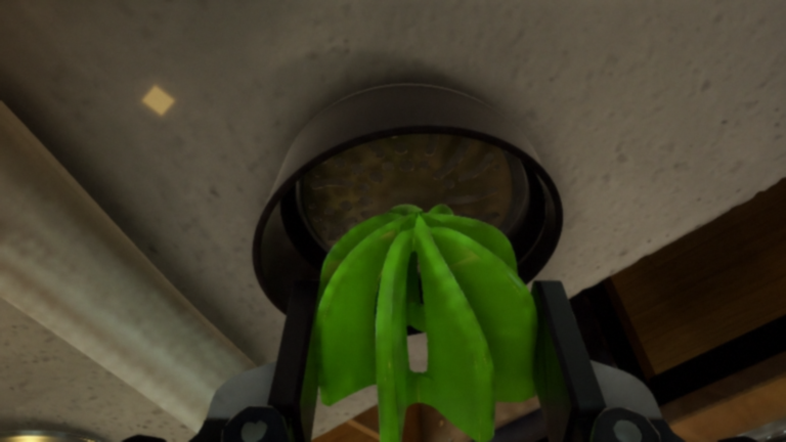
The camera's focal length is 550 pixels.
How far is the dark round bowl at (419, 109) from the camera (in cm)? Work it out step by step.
Actual size ~ 7.5 cm
Edge pixels: (263, 209), (547, 173)
Apparent size = sqrt((547 - 263)**2 + (209 - 173)**2) = 286 px
Depth = focal length * actual size / apparent size = 550 * 7.5 / 286 = 14.4 cm
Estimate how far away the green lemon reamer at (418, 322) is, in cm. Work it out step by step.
Actual size ~ 5.2 cm
Edge pixels: (315, 322), (538, 322)
Apparent size = 538 - 315 = 223 px
Depth = focal length * actual size / apparent size = 550 * 5.2 / 223 = 12.8 cm
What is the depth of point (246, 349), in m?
0.234
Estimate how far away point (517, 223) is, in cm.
18.5
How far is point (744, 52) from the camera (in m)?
0.155
